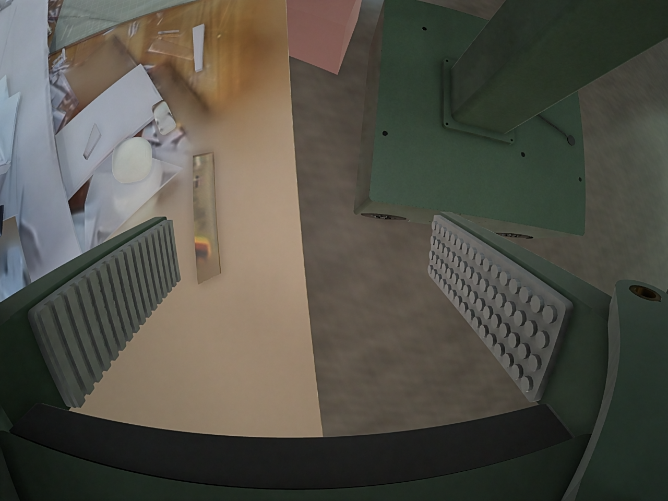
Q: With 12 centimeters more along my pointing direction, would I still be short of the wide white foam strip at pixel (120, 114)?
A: yes
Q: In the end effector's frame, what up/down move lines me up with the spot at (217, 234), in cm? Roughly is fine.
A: In gripper coordinates, the vertical correction needed to align with the spot at (217, 234) is 4 centimeters down.
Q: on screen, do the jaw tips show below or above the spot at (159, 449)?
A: In the shot, the jaw tips are above the spot at (159, 449).
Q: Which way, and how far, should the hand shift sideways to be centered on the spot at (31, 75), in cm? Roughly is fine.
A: It comes to 31 centimeters left.
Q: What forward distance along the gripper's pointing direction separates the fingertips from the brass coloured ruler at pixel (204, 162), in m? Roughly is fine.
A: Around 0.16 meters to go.
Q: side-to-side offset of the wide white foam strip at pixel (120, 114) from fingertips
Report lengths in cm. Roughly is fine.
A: For the wide white foam strip at pixel (120, 114): 18 centimeters left.
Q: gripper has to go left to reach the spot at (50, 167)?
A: yes
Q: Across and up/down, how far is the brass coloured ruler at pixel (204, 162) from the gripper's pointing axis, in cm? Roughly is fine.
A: The in-plane displacement from the gripper axis to the brass coloured ruler at pixel (204, 162) amounts to 9 centimeters left and 2 centimeters up.
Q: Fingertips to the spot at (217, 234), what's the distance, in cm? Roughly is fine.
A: 16 centimeters, roughly.
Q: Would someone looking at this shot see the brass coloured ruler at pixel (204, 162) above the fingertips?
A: Yes.
